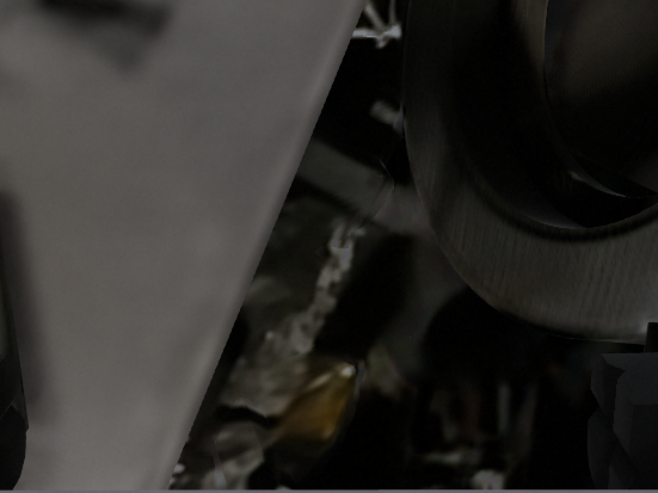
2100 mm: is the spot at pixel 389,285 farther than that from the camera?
No.
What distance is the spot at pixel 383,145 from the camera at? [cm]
That's 89.9 cm.
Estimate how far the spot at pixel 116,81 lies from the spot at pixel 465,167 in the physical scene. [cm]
That's roughly 55.8 cm.
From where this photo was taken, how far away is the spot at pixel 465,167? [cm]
Close to 77.0 cm.
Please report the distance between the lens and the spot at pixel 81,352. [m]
Around 0.258 m.
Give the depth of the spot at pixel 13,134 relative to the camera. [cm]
I'd estimate 23.9 cm.
